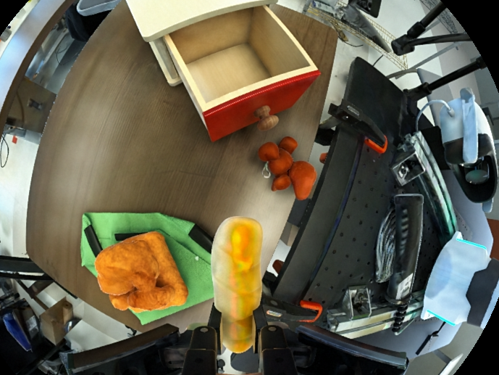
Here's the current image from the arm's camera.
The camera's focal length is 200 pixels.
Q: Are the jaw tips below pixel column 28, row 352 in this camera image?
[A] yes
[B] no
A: [B] no
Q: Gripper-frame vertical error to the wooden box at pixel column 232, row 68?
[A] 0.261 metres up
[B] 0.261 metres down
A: [A] 0.261 metres up
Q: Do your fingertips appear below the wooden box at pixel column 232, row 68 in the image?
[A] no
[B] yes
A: [B] yes
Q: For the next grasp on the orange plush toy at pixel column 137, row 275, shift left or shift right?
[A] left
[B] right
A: [A] left
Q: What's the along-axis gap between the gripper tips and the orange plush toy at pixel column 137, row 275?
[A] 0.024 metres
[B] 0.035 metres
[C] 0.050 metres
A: [C] 0.050 metres
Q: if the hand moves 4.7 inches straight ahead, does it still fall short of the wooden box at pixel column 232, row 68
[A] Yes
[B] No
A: [B] No
